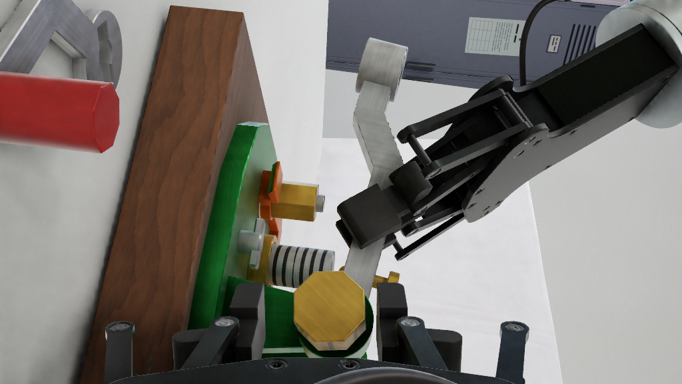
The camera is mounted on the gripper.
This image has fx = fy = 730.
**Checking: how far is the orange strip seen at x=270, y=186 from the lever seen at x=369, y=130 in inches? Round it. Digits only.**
2

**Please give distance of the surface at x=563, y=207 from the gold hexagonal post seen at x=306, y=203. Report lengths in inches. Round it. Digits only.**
48

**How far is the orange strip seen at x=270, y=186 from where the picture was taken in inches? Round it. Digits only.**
11

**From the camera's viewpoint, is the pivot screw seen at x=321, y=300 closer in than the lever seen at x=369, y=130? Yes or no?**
yes

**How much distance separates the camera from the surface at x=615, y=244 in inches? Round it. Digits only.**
53

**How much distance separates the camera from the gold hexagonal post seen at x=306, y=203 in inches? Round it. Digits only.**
11

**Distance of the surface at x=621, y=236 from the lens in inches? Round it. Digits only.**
54

